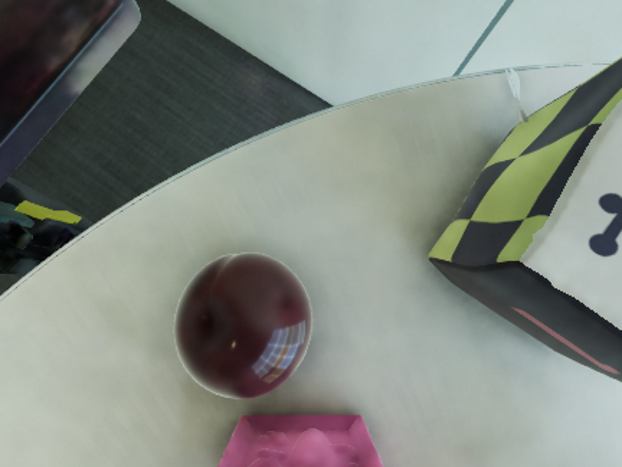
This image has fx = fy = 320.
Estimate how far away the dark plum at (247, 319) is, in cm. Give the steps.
Physical size ≈ 5.0 cm
Opposite edges: (191, 376), (294, 273)
Size in pixels = √((294 - 191)² + (376 - 273)²) = 146 px
Distance = focal length × physical size / size in pixels = 320 × 5.0 / 146 = 11.0 cm
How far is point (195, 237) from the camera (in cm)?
16.0
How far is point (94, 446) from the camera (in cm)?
14.9
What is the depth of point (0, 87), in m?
0.214
